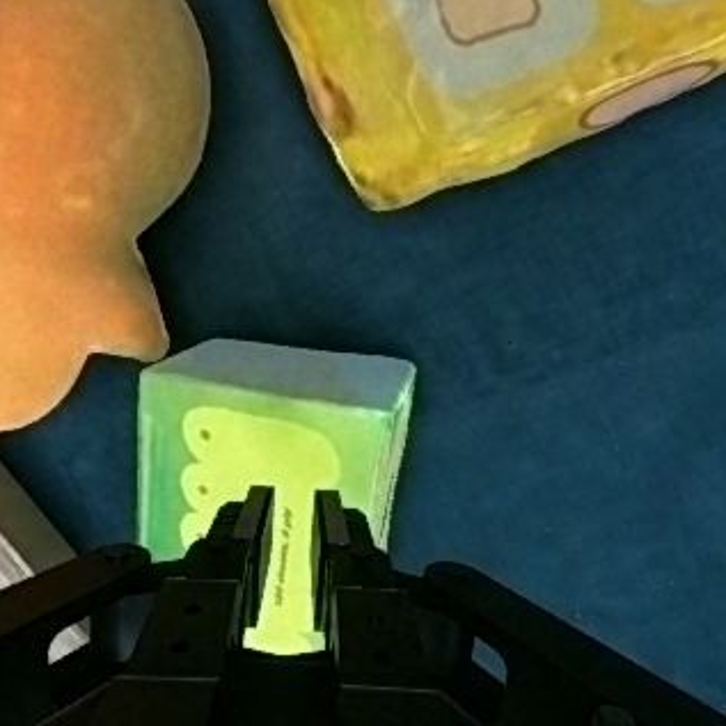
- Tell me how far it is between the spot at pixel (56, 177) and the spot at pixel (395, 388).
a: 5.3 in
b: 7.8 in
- a
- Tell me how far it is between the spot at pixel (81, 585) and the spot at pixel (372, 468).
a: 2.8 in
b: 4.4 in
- b
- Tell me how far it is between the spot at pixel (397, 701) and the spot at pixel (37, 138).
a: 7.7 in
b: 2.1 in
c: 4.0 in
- a
